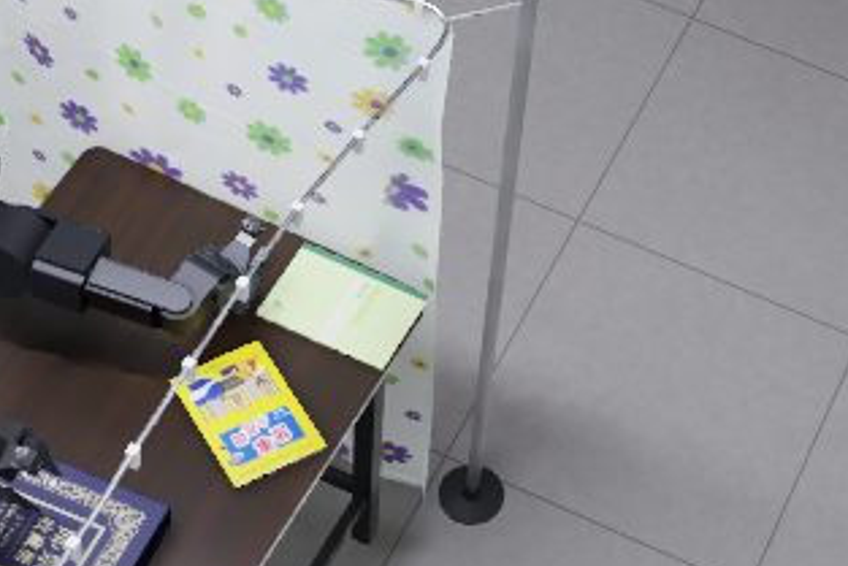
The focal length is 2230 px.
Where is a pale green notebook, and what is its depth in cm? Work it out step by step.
Pixel: (331, 285)
Edge pixels: (282, 278), (406, 333)
Span in pixels = sqrt((406 - 282)^2 + (333 - 278)^2) = 136 px
Physical span ≈ 21.0 cm
Distance = focal length * physical span / span in pixels = 2230 * 21.0 / 136 = 344.3 cm
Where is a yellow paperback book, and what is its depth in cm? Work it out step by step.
Pixel: (264, 440)
Edge pixels: (208, 441), (289, 390)
Span in pixels = sqrt((289 - 208)^2 + (441 - 390)^2) = 96 px
Physical span ≈ 14.1 cm
Distance = focal length * physical span / span in pixels = 2230 * 14.1 / 96 = 327.5 cm
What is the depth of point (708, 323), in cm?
430.4
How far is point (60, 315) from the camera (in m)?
3.319
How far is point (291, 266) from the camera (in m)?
3.396
